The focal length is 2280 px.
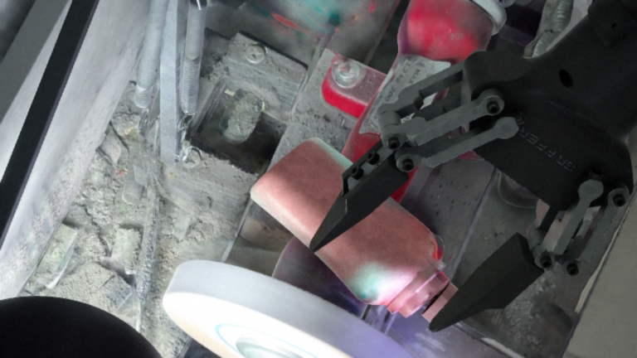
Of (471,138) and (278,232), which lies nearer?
(471,138)

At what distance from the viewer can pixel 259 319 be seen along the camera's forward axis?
3.636ft

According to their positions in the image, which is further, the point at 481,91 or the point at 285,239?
the point at 285,239

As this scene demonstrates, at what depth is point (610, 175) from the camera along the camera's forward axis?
3.221ft

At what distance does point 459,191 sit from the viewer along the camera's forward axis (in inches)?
48.26

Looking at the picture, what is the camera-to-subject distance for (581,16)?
3.995 ft

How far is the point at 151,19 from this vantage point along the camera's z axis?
1096mm

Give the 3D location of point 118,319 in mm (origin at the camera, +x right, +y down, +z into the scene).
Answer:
(-90, 63, 1023)

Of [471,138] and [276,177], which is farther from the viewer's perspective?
[276,177]

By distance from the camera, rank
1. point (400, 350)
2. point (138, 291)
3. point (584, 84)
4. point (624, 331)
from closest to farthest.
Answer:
point (584, 84)
point (400, 350)
point (138, 291)
point (624, 331)

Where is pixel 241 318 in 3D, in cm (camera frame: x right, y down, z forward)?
(-3.8, 6.9, 112.2)

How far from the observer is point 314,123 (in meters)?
1.234

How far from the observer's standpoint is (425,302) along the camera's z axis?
114.5 cm

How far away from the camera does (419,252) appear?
1134mm

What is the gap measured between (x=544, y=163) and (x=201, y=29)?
0.202 metres

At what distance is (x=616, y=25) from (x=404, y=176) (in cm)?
11.3

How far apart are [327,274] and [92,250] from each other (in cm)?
15.0

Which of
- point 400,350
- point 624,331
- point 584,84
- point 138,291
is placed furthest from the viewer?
point 624,331

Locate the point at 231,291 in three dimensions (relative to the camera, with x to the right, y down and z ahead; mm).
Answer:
(-42, 55, 1110)

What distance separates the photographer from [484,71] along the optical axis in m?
0.954

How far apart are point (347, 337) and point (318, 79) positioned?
0.634 ft

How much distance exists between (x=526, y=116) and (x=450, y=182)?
270 millimetres

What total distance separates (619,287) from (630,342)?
0.054 meters
